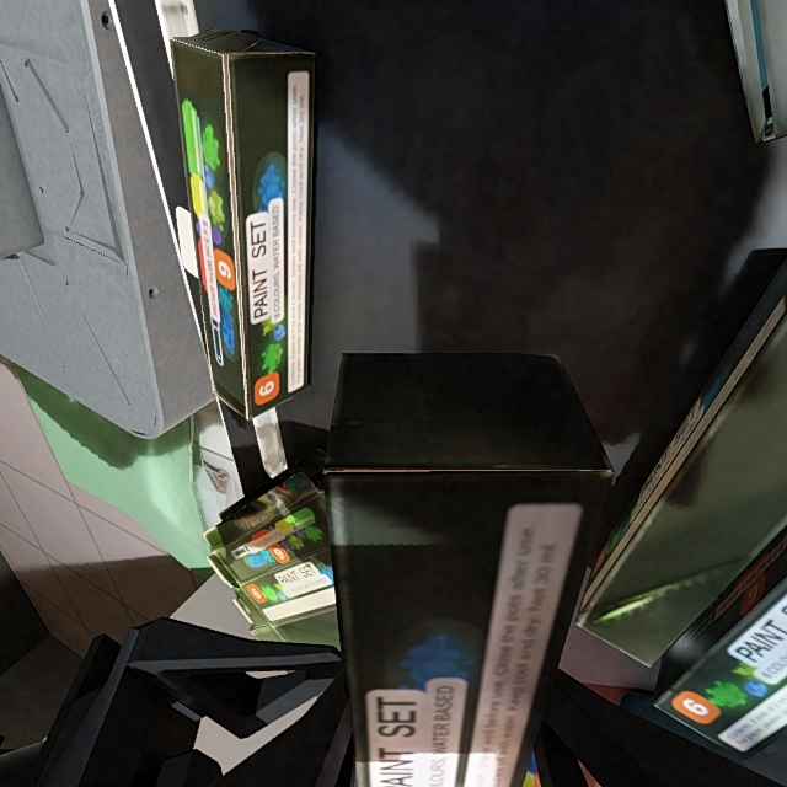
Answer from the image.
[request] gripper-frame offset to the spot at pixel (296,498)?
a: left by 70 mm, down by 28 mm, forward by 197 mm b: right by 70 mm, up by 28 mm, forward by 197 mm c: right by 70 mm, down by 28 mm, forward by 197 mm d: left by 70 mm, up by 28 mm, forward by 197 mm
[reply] a
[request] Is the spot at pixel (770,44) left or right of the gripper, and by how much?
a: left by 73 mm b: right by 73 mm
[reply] b
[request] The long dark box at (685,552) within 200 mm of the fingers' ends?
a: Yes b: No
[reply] a
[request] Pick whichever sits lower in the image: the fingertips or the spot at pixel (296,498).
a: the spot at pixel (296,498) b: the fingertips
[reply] b
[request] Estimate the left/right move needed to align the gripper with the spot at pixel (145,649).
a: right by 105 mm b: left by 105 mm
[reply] b
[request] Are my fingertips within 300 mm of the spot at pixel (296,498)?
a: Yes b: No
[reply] a
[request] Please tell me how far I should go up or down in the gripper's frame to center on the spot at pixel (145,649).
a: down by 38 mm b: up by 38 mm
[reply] a
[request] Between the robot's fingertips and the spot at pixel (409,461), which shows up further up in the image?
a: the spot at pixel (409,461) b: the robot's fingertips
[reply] a
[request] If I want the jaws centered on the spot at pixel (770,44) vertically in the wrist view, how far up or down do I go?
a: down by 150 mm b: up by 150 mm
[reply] b
